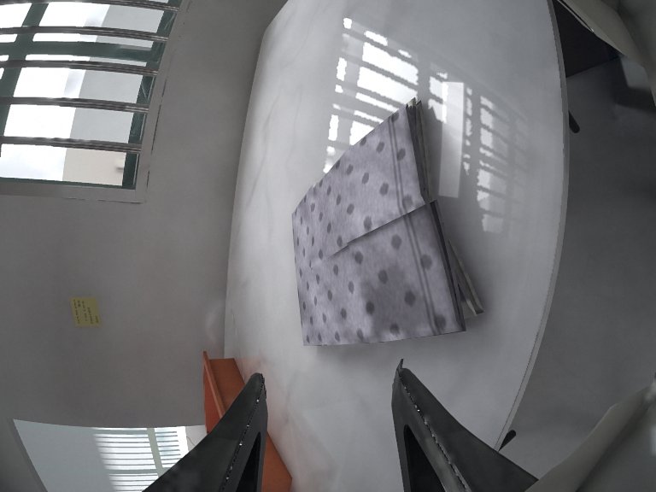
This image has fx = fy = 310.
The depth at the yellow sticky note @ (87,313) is 0.579 m.
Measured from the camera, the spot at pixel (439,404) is 0.073 m away.
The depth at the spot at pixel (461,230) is 0.183 m.
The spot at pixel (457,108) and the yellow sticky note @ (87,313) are 0.825 m apart.
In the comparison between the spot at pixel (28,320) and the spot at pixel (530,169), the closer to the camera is the spot at pixel (530,169).
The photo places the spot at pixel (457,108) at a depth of 0.185 m.
